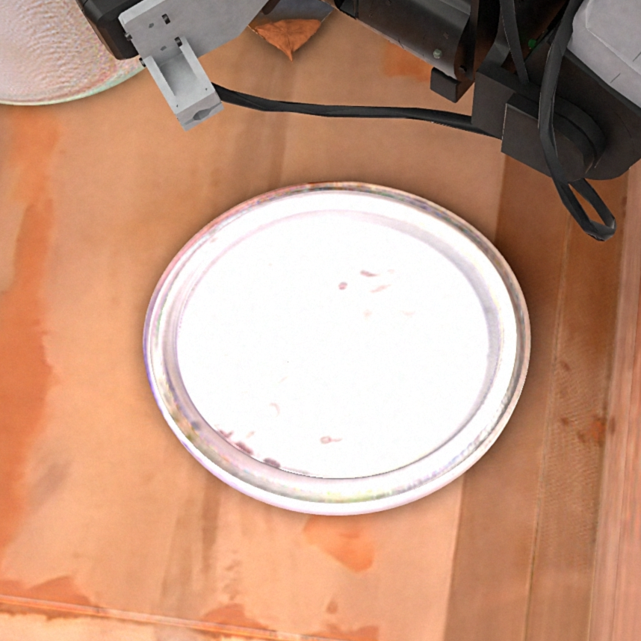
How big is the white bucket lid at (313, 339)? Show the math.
Physical size ≈ 18.7 cm
Endpoints: (155, 287), (515, 407)
Apparent size = √((515 - 155)² + (407 - 287)²) = 379 px
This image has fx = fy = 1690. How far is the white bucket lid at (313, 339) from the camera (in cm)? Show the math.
Distance from the camera = focal length × physical size / apparent size = 1690 × 18.7 / 379 = 83.4 cm
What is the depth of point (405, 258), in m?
0.835
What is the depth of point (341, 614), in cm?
75.5
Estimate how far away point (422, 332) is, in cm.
81.2
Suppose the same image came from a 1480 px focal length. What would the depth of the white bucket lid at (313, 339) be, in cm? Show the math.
Distance from the camera = focal length × physical size / apparent size = 1480 × 18.7 / 379 = 73.0 cm
